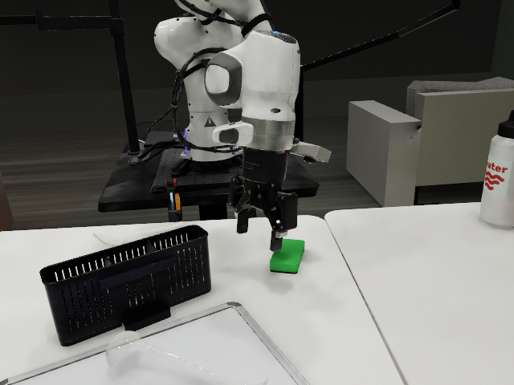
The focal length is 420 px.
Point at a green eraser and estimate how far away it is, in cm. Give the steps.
Position in the image: (289, 251)
Edge pixels: (272, 254), (301, 257)
Size in the image = √((301 − 272)² + (257 − 254)²) = 29 px
Actual size ≈ 5.8 cm
Depth = focal length × actual size / size in the image = 420 × 5.8 / 29 = 84.0 cm
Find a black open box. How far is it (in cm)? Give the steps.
Position in the image: (78, 308)
Edge pixels: (50, 310), (210, 264)
Size in the image = √((210 − 50)² + (310 − 264)²) = 166 px
Actual size ≈ 25.4 cm
Depth = focal length × actual size / size in the image = 420 × 25.4 / 166 = 64.3 cm
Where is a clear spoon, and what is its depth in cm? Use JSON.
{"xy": [116, 242], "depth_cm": 94.9}
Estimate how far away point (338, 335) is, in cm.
63.7
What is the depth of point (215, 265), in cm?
84.1
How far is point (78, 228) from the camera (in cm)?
102.8
